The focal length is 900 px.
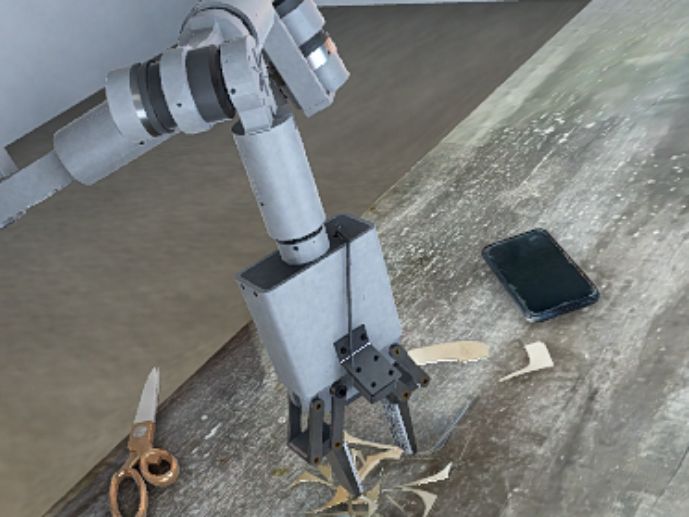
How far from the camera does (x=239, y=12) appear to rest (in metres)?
0.641

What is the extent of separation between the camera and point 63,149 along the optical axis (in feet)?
2.801

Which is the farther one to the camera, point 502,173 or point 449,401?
point 502,173

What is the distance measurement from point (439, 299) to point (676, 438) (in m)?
0.321

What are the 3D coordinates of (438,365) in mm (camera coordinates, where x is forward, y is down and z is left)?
(893, 107, -94)

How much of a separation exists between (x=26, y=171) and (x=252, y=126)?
405 millimetres

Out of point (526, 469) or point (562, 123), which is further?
point (562, 123)

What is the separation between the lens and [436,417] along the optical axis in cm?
83.1

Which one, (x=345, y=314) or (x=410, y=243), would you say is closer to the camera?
(x=345, y=314)

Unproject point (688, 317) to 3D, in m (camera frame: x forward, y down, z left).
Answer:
(0.858, 0.057, -0.331)

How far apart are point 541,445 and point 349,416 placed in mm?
192

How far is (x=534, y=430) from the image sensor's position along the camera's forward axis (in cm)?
78.5

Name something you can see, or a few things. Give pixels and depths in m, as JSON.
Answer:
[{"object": "scissors", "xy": [145, 410], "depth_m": 0.933}, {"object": "black phone", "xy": [538, 277], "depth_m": 0.957}]

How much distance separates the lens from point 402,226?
113.9 cm

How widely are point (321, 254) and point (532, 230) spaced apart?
0.491 m

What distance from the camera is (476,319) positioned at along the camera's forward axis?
37.00 inches

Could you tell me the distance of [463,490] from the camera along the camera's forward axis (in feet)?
2.455

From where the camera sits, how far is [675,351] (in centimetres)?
82.4
